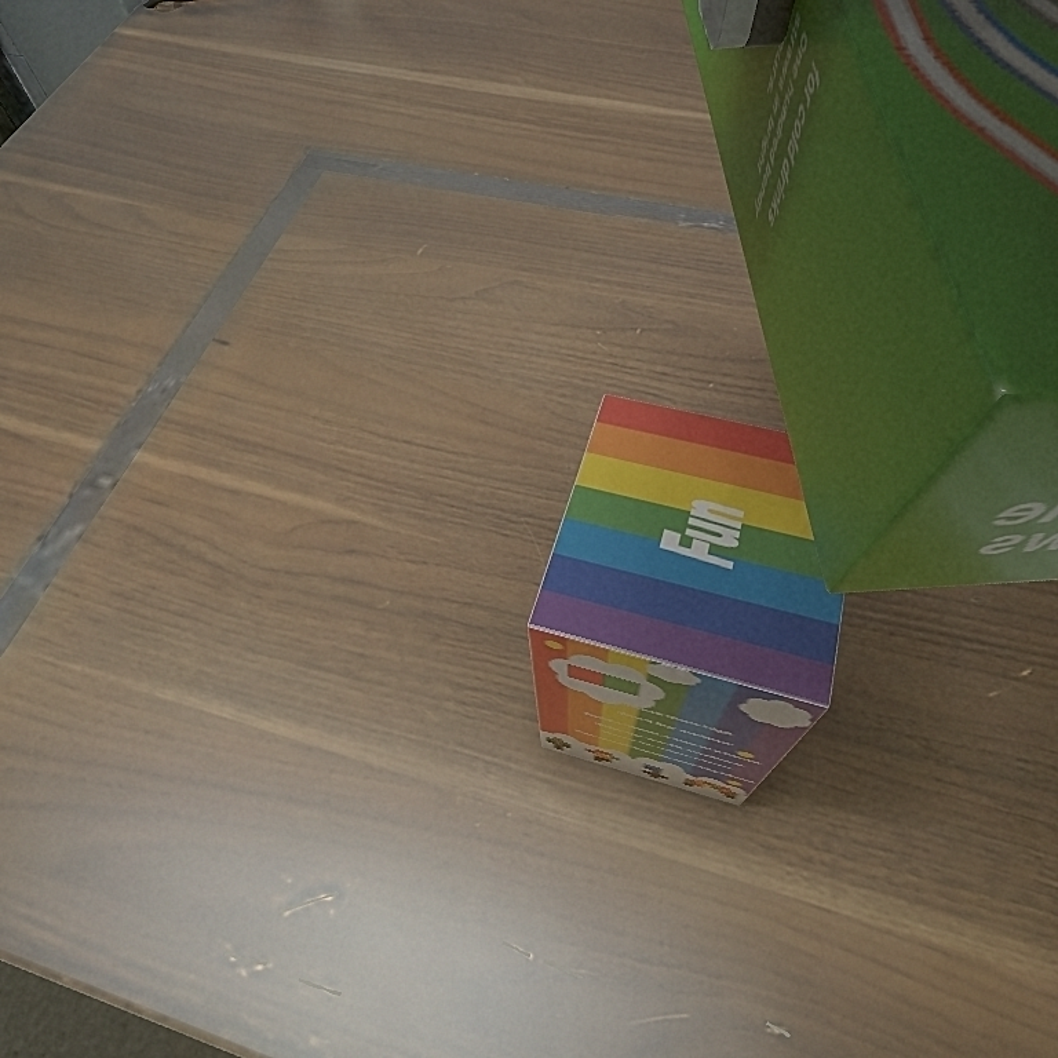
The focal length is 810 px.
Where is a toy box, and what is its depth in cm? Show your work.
Position in the image: (718, 590)
Endpoints: (549, 555), (838, 641)
Size in the image = √((838 − 549)² + (641 − 555)²) = 302 px
True size ≈ 8.2 cm
Distance = focal length × true size / size in the image = 810 × 8.2 / 302 = 22.0 cm
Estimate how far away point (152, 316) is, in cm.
47.0
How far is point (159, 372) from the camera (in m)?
0.448
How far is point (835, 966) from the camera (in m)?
0.294
